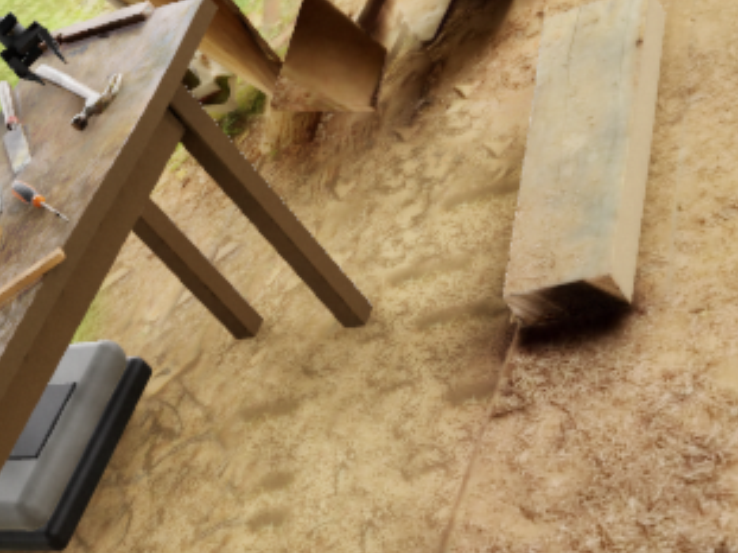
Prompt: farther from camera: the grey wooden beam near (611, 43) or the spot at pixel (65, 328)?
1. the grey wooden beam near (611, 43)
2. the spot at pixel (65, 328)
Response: 1. the grey wooden beam near (611, 43)

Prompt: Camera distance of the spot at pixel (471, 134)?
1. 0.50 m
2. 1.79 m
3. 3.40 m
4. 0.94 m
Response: 3. 3.40 m

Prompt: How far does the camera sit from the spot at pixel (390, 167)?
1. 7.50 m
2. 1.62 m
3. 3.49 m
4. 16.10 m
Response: 3. 3.49 m

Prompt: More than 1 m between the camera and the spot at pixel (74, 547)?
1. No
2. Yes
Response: 2. Yes

